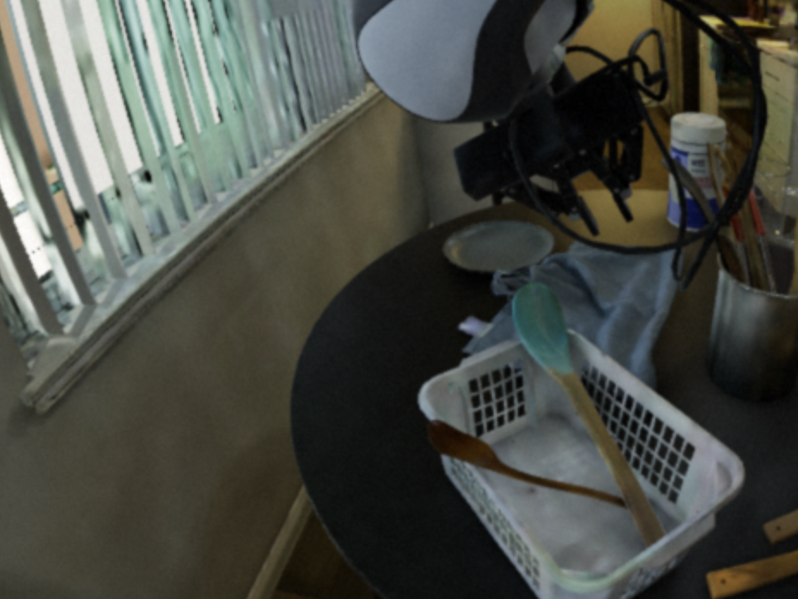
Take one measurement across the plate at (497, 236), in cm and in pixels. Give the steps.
True size ≈ 19.8 cm
Opposite edges: (444, 247), (553, 247)
Size in the image = 553 − 444 = 109 px
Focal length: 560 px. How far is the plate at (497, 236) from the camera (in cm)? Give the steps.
Depth = focal length × true size ÷ size in the image = 560 × 19.8 ÷ 109 = 101.7 cm
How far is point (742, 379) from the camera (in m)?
0.560
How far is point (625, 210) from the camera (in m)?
0.472
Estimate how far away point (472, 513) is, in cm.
53.1
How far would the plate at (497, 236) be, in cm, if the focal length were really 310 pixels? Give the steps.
Depth = focal length × true size ÷ size in the image = 310 × 19.8 ÷ 109 = 56.3 cm
